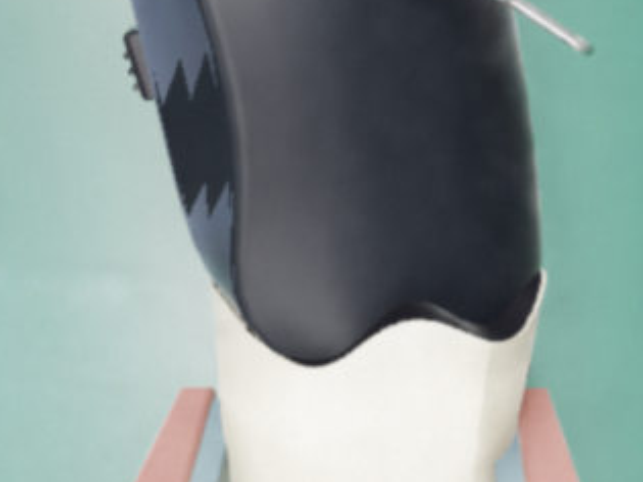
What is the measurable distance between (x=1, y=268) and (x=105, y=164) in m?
0.02

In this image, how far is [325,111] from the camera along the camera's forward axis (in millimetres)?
138

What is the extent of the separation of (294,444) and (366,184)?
0.097 feet

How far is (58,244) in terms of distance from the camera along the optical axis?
0.21 m

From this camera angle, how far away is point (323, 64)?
0.447 feet

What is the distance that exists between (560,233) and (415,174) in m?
0.07

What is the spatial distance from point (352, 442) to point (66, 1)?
0.279 ft

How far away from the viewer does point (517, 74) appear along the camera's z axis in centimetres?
15.2

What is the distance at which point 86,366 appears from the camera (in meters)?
0.22

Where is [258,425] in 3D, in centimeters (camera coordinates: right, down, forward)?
(-0.7, 2.0, 15.4)

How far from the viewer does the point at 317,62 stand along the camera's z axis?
0.446 ft

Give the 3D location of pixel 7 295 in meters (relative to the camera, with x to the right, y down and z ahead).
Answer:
(-0.046, 0.008, 0.213)

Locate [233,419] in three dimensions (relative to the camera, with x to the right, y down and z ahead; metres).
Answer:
(-0.010, 0.020, 0.158)

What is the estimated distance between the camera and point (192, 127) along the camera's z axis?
0.463ft

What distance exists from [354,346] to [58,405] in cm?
8.4

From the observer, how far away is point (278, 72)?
0.14m

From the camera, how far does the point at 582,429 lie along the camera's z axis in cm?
22.1
